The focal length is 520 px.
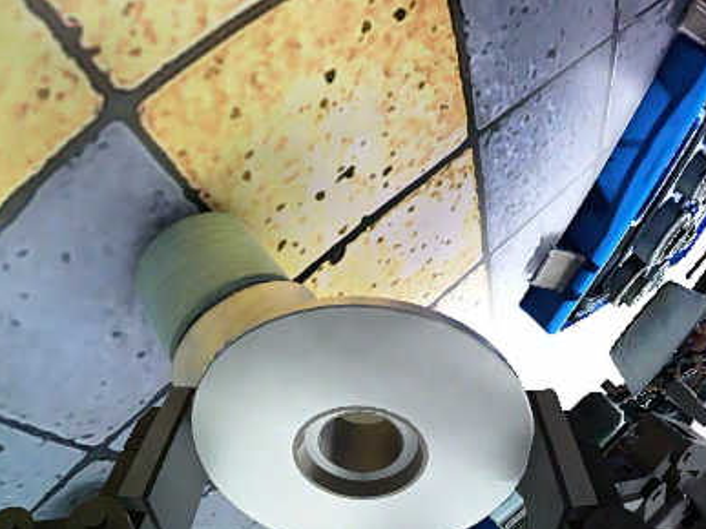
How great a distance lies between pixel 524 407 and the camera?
0.324ft

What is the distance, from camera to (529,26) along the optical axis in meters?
0.28

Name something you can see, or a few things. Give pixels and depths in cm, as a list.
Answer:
- silver disc [424, 402]: 9.9 cm
- blue plastic tool case [644, 150]: 45.1 cm

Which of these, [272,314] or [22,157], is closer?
[272,314]

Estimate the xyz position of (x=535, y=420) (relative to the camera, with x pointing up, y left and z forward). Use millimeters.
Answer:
(-33, -38, 101)

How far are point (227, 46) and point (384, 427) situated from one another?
147 mm

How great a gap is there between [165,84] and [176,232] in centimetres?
6.1

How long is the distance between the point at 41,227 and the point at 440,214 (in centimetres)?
25.3

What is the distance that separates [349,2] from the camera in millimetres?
201

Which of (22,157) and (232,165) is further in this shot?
(232,165)

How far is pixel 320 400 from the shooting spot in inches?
3.97

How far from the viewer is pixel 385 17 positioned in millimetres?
217

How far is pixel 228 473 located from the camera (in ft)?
0.37

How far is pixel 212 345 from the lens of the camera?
0.17 meters

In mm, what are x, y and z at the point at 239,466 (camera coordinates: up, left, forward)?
(-45, 26, 111)

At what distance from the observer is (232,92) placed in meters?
0.20

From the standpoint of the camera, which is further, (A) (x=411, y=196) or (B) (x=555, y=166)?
(B) (x=555, y=166)

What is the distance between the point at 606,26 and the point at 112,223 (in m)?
0.35
